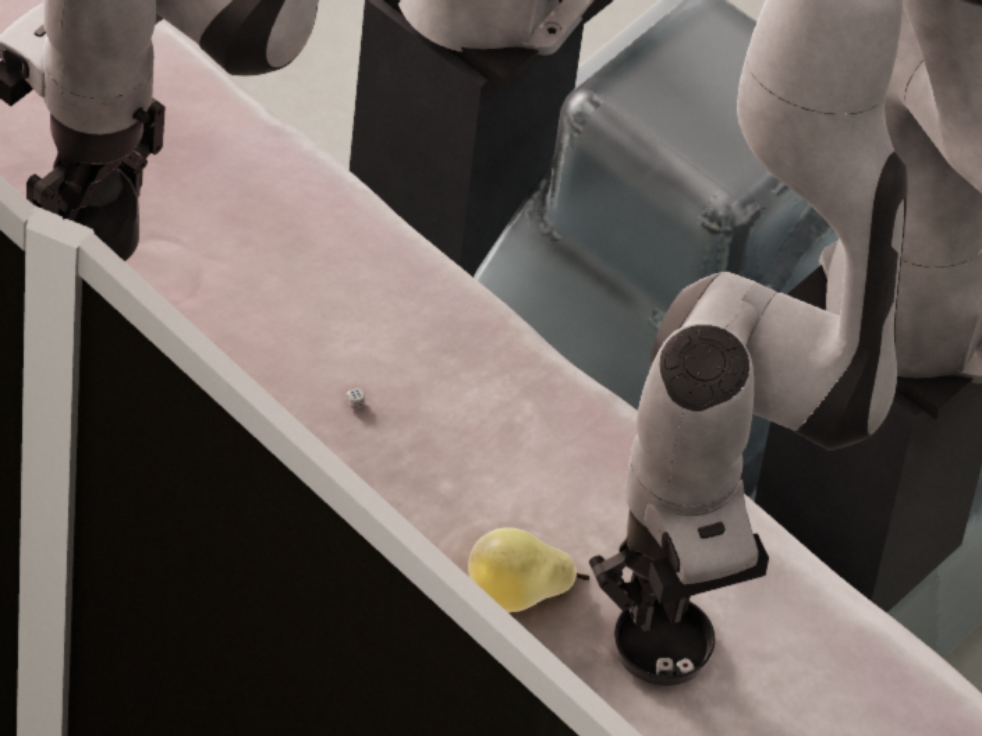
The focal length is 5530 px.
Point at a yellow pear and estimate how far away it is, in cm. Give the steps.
Pixel: (520, 572)
Endpoints: (485, 535), (552, 596)
Span in the image = √((552 - 485)² + (596 - 535)²) = 91 px
Real span ≈ 7.6 cm
Distance = focal length · real span / span in the image = 5530 · 7.6 / 91 = 461.8 cm
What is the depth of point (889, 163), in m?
4.196
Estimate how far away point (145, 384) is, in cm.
346.1
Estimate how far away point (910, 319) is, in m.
4.650
